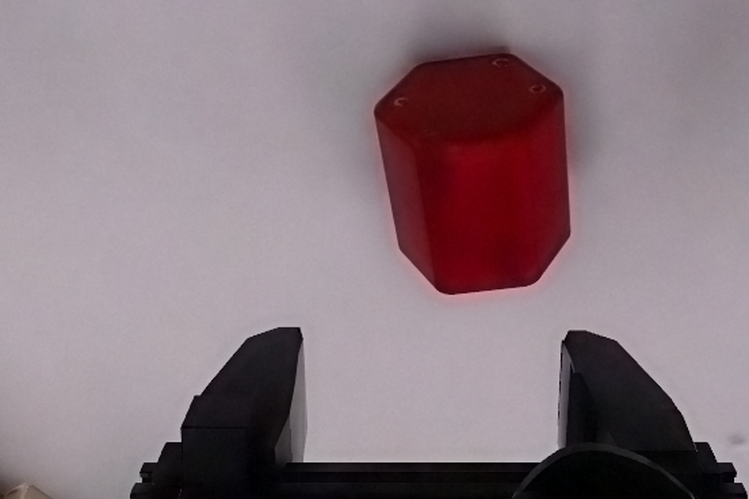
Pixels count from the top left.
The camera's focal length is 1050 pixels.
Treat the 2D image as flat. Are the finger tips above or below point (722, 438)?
above
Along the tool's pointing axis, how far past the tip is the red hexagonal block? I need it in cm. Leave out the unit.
2.1
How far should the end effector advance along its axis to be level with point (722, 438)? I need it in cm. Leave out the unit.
9.8
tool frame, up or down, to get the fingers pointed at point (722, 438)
down
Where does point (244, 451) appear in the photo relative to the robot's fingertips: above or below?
below
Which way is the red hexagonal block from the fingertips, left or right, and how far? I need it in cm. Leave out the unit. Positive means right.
0.8
